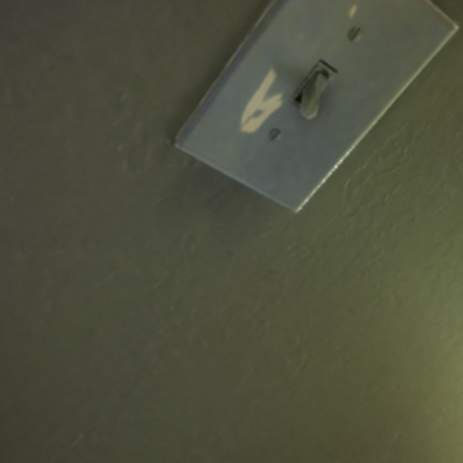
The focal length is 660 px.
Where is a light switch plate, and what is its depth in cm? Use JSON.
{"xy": [295, 40], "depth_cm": 29.8}
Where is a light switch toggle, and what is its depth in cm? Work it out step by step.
Pixel: (307, 99)
Edge pixels: (304, 116), (320, 72)
Size in pixels = √((320 - 304)² + (116 - 72)²) = 47 px
True size ≈ 2.2 cm
Distance = focal length · true size / size in pixels = 660 · 2.2 / 47 = 30.9 cm
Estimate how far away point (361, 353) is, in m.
0.44
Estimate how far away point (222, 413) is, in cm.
44.9
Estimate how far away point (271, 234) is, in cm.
36.5
